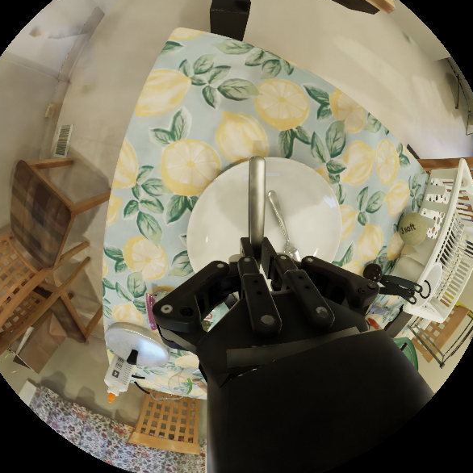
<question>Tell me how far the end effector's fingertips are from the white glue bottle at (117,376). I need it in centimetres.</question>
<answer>Roughly 45.0 cm.</answer>
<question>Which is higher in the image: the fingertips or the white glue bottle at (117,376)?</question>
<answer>The fingertips.</answer>
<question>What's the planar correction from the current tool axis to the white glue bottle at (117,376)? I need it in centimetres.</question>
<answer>27.4 cm left, then 35.7 cm down.</answer>
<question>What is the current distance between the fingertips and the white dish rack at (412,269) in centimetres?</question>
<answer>Roughly 37.4 cm.</answer>
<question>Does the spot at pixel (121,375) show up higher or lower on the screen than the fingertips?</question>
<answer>Lower.</answer>
